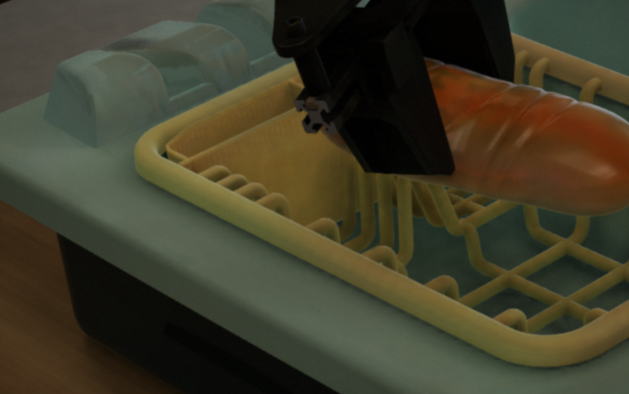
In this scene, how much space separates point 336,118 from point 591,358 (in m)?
0.091

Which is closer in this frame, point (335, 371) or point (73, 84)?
point (335, 371)

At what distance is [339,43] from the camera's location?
63.1cm

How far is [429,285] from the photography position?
66.7cm

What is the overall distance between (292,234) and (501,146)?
70 mm

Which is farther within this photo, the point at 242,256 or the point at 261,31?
the point at 261,31

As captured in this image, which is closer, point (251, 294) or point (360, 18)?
point (360, 18)

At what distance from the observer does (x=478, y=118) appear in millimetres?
667

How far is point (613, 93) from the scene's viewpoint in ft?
2.499

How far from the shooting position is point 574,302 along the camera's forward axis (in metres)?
0.748

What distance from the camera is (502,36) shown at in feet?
2.224

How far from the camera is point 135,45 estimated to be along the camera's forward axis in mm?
789

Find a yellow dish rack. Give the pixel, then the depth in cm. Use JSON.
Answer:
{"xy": [261, 169], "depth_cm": 76.0}

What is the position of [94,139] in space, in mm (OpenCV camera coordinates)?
(-68, -18, 767)

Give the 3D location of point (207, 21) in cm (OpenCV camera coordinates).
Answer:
(-3.5, -5.7, 81.1)

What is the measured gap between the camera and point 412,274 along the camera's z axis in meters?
0.789

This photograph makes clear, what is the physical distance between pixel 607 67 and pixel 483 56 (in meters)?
0.206

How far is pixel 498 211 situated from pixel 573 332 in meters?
0.146
